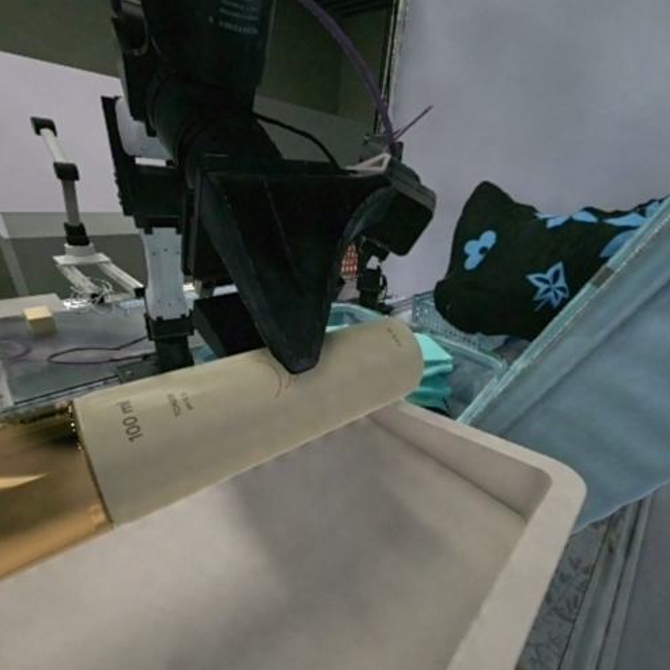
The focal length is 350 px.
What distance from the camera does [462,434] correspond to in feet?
0.684

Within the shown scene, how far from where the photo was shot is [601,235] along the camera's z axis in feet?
2.470

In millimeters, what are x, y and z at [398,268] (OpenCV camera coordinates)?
(257, -256, 1393)

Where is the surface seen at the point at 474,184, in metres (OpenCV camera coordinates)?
(0.442, -0.466, 1.116)

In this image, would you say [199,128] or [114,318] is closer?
[199,128]

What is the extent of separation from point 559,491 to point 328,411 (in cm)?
12.5

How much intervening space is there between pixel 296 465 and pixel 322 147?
198 millimetres

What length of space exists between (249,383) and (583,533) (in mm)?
567

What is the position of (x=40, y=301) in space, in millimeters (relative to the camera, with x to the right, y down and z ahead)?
(-820, -89, 1012)

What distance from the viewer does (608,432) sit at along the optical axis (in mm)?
213

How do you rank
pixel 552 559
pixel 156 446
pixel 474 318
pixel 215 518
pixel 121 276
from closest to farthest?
pixel 156 446
pixel 552 559
pixel 215 518
pixel 474 318
pixel 121 276

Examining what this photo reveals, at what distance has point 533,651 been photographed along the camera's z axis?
320 mm

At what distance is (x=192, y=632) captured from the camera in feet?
0.422

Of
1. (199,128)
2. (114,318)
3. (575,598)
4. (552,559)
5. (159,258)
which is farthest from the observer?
(114,318)

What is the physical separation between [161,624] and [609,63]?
4.091 feet

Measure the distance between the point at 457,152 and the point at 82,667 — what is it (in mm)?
1321

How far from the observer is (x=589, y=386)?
0.215 m

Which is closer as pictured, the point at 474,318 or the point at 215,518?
the point at 215,518

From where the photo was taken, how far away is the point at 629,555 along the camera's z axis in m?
0.440

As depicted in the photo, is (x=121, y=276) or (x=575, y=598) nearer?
(x=575, y=598)

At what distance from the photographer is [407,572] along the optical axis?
0.507 feet

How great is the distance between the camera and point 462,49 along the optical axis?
107.0 cm
